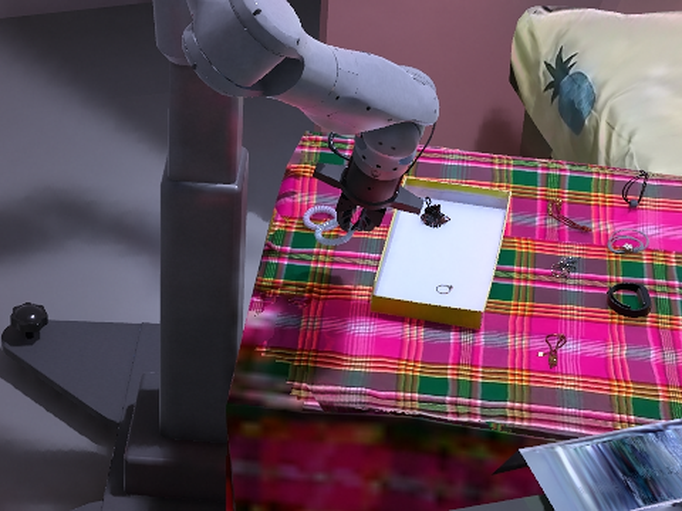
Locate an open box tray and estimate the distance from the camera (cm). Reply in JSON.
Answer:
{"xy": [456, 256], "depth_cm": 296.9}

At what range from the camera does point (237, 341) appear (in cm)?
323.8

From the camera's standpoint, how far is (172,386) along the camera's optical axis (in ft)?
10.76

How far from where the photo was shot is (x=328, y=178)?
277.5cm

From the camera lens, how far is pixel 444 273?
293.6 centimetres

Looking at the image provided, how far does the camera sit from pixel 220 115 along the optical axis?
298.8cm

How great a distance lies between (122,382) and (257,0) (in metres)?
1.34

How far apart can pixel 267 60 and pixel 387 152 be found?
302mm

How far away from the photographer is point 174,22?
2.87 m

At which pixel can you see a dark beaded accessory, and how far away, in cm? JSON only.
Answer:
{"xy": [435, 213], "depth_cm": 301.4}

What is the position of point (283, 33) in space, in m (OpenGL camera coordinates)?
(-0.064, 0.248, -2.365)

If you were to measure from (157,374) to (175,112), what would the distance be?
0.63m

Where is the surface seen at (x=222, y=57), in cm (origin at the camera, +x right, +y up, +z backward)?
(-13.3, 22.2, -237.4)

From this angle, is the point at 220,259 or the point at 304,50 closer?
the point at 304,50

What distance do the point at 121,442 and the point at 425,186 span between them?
73.7 centimetres

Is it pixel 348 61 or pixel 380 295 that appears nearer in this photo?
pixel 348 61

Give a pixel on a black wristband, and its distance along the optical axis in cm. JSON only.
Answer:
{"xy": [644, 305], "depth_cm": 288.3}

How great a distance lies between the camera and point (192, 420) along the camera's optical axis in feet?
10.89

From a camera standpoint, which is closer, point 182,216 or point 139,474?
point 182,216

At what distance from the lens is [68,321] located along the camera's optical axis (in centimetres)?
370.1
